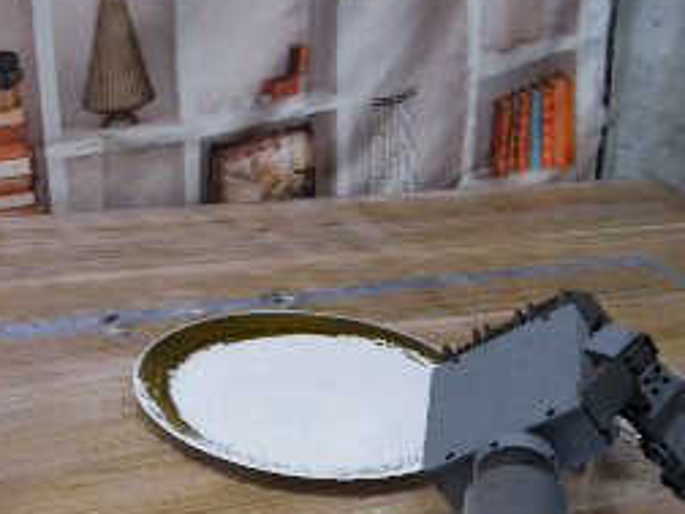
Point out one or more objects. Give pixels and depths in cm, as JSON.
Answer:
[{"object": "white plate", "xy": [373, 373], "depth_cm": 87.5}]

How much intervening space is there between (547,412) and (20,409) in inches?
15.15

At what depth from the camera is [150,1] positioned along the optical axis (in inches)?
44.51

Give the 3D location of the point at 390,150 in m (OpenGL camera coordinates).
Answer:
(0.055, 0.126, -1.349)

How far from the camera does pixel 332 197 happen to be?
130.4 centimetres

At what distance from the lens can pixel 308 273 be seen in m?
1.070

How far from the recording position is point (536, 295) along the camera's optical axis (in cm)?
108.1

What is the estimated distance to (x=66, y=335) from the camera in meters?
0.882

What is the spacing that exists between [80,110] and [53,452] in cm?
50.5

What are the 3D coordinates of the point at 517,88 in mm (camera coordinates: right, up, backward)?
(214, 207, -1420)

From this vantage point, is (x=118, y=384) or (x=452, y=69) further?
(x=452, y=69)

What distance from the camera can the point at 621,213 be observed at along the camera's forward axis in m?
1.358

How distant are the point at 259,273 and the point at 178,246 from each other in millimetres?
100

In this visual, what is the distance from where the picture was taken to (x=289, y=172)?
1280 millimetres

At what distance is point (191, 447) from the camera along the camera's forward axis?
0.743 meters

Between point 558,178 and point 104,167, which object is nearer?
point 104,167

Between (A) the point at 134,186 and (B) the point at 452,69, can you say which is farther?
(B) the point at 452,69

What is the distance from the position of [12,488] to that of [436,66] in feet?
2.730
